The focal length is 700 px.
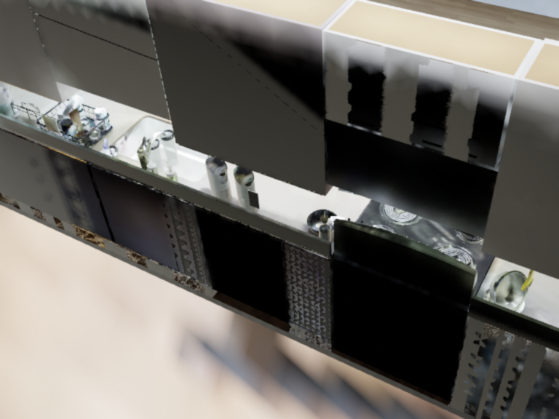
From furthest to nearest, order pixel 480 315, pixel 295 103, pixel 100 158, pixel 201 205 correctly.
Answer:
1. pixel 100 158
2. pixel 201 205
3. pixel 480 315
4. pixel 295 103

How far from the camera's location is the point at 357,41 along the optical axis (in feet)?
9.043

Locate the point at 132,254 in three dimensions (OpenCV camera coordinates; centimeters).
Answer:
(-107.6, 33.2, 508.0)

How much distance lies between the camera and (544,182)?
2699 millimetres

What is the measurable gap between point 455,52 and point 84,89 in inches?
86.86

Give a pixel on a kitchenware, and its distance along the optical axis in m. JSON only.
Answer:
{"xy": [68, 126], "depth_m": 4.523}

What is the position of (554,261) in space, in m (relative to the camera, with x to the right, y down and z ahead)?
(1.157, 0.219, 2.932)

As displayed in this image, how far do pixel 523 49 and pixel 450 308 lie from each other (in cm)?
143.1

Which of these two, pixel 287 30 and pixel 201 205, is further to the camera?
pixel 201 205

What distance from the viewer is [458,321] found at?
354.9 cm

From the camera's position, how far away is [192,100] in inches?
137.68

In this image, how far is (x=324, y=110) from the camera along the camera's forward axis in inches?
121.12

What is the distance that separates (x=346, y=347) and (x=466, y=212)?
1553 millimetres

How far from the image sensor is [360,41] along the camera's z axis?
2.749 metres

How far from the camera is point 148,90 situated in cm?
363.7

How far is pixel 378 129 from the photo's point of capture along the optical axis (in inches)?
117.90

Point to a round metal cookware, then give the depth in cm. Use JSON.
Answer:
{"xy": [512, 286], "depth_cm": 344.1}

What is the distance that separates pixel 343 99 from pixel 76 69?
66.22 inches

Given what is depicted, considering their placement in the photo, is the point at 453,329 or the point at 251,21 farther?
the point at 453,329
